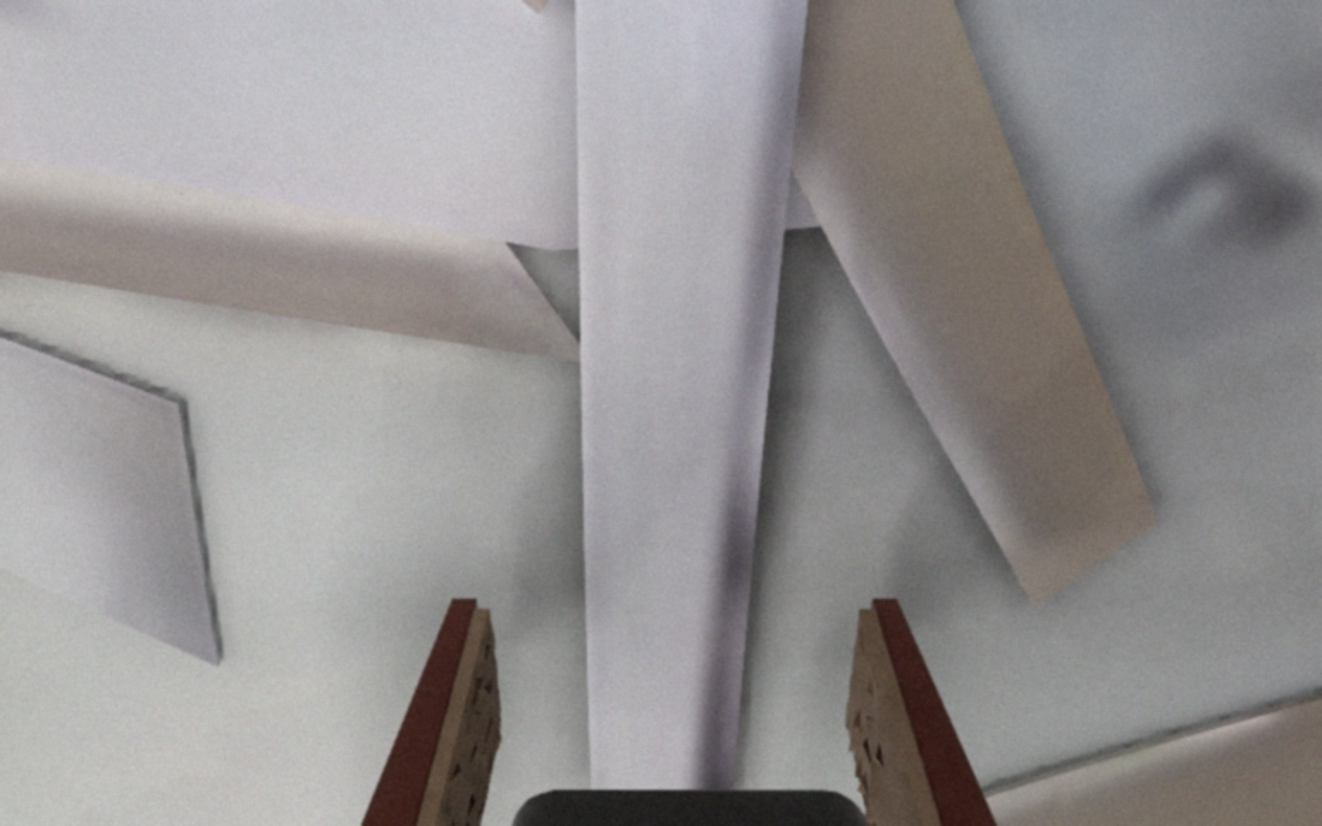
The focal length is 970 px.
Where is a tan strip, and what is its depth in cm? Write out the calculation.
Location: (914, 110)
Edge pixels: (872, 322), (1049, 252)
Size in pixels = √((1049 - 872)² + (322 - 252)²) = 190 px
Physical size ≈ 2.5 cm
Depth = focal length · physical size / size in pixels = 970 · 2.5 / 190 = 12.8 cm
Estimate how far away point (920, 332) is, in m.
0.13
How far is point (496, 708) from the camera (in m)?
0.14
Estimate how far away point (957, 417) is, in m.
0.14
